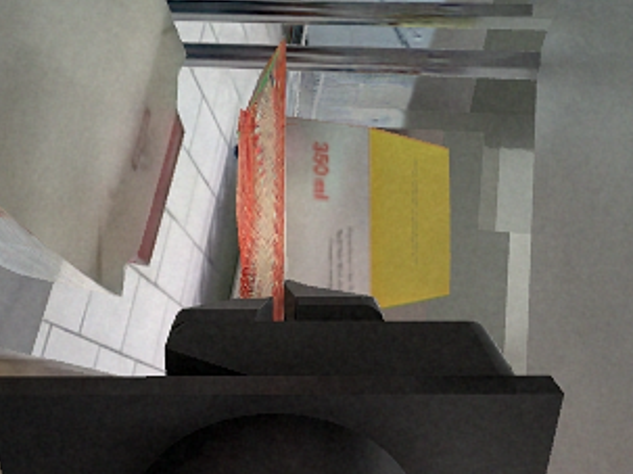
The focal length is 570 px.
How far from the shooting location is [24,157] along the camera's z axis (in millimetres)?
377

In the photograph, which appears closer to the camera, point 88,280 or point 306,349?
point 306,349

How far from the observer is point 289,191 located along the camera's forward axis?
28.4 centimetres

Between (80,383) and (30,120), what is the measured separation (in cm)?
33.4

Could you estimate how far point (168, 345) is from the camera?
0.381ft

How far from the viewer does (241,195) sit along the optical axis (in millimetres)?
146

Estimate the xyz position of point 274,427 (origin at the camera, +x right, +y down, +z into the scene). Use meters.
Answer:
(-0.007, 0.033, 0.097)

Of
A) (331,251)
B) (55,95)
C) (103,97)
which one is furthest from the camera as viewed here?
(103,97)

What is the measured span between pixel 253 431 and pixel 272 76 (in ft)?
0.357

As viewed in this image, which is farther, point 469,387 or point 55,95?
point 55,95

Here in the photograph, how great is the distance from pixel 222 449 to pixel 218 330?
1.29 inches

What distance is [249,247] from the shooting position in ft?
0.494

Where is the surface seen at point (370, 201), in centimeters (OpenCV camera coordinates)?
(2.5, -1.6, 26.4)

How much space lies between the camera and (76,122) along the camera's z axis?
1.431 feet

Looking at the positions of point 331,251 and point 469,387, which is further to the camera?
point 331,251

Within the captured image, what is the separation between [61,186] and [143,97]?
0.157 meters

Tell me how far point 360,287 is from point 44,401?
182 mm

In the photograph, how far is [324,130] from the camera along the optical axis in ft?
0.901

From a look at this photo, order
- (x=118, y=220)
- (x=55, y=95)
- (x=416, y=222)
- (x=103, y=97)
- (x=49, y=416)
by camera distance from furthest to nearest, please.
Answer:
1. (x=118, y=220)
2. (x=103, y=97)
3. (x=55, y=95)
4. (x=416, y=222)
5. (x=49, y=416)

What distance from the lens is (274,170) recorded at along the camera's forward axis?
0.168m

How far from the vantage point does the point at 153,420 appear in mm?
100

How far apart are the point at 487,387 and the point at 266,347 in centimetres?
4.4

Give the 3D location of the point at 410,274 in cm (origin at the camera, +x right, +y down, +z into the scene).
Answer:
(4.8, 1.9, 29.4)
